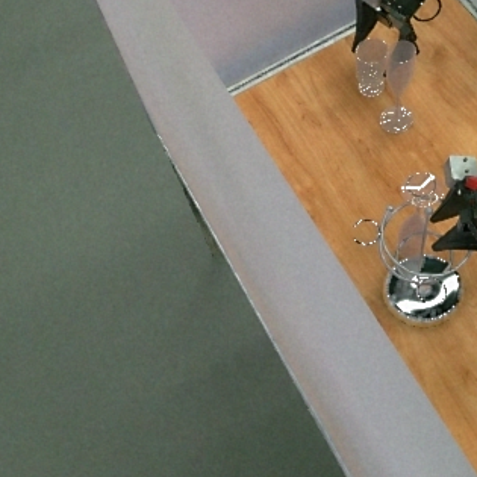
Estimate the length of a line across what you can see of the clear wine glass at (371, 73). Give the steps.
True span ~ 12.6 cm
Endpoints: (371, 37), (371, 96)
Span in pixels = 96 - 37 = 59 px
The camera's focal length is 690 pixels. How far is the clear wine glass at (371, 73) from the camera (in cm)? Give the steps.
Depth = focal length * true span / span in pixels = 690 * 12.6 / 59 = 147.4 cm
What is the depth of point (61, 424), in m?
2.227
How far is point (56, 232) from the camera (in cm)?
250.1
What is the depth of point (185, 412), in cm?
215.3
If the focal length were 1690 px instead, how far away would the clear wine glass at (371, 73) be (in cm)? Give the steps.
Depth = focal length * true span / span in pixels = 1690 * 12.6 / 59 = 360.9 cm
